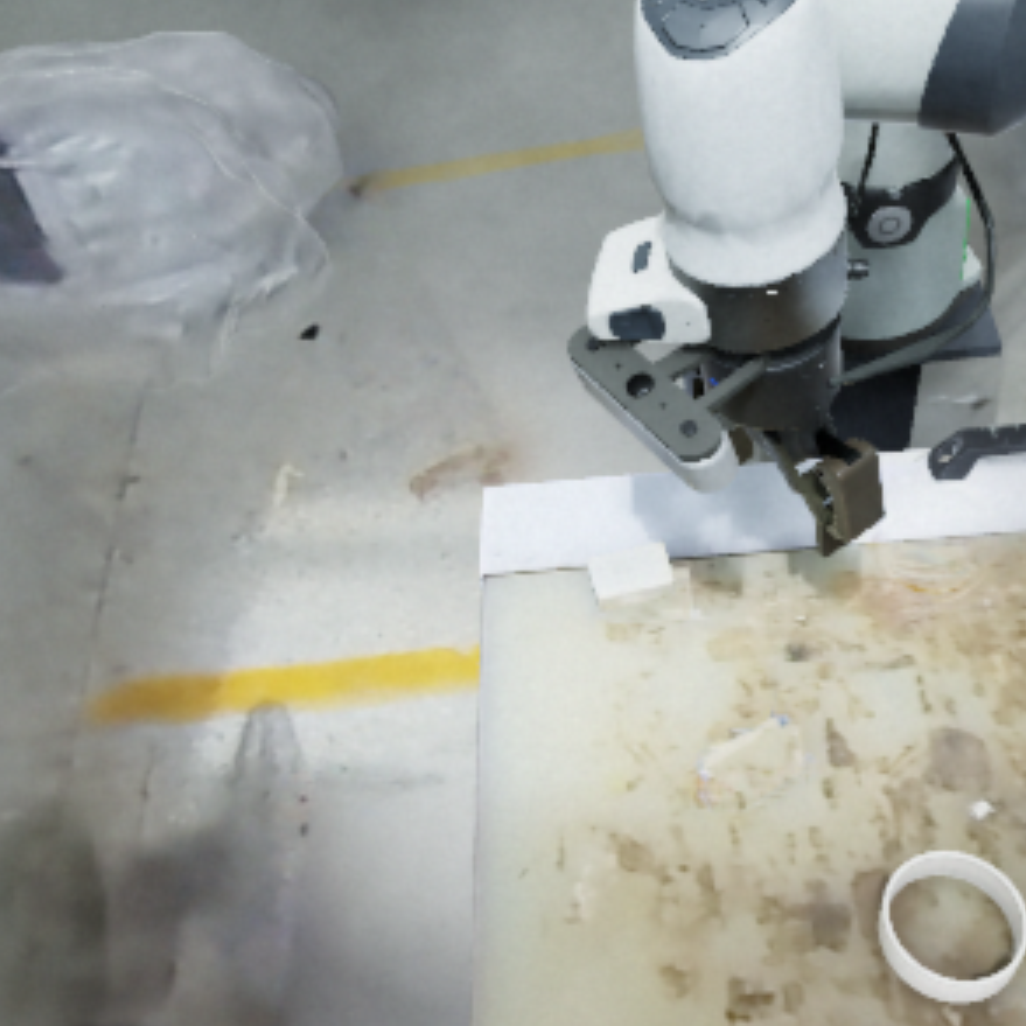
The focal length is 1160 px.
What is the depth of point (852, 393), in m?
1.09
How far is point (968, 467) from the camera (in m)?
0.91
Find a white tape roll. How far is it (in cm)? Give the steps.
Location: (964, 866)
Endpoints: (954, 851), (954, 1000)
Size in pixels = 1000 - 851 = 149 px
Actual size ≈ 8.6 cm
Distance = focal length * actual size / size in pixels = 1160 * 8.6 / 149 = 67.0 cm
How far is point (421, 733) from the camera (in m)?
1.91
